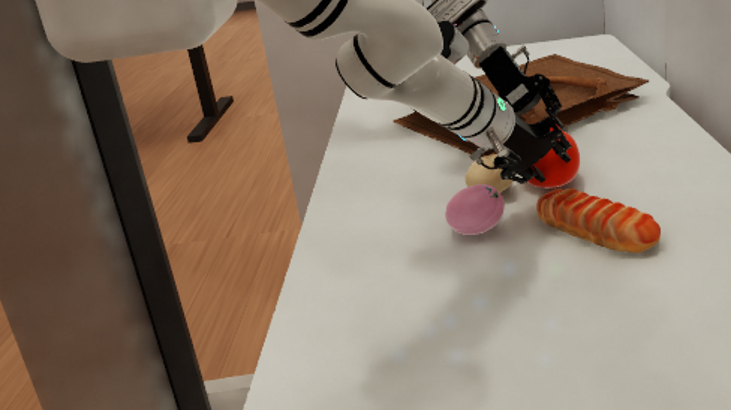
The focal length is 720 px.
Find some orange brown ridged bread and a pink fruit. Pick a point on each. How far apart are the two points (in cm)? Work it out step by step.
Orange brown ridged bread: at (619, 225), depth ≈ 75.9 cm
Pink fruit: at (471, 201), depth ≈ 80.7 cm
Offset in the image plane ≈ 15.8 cm
Depth offset = 80.7 - 75.9 = 4.8 cm
Total distance = √(offset in the image plane² + depth offset²) = √(15.8² + 4.8²) = 16.5 cm
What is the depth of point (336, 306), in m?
0.73
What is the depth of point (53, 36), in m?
0.78
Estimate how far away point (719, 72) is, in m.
1.04
